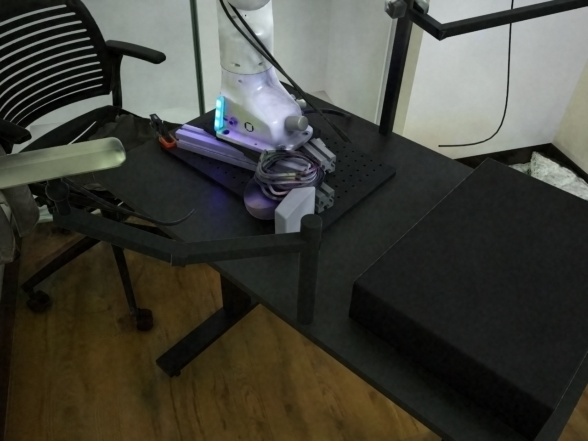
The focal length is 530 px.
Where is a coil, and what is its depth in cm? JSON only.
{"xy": [261, 173], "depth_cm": 101.0}
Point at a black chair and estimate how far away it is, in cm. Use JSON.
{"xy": [10, 134], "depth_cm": 128.5}
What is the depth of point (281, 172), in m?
1.123
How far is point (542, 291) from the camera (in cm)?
82.4
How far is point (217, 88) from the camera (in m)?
2.792
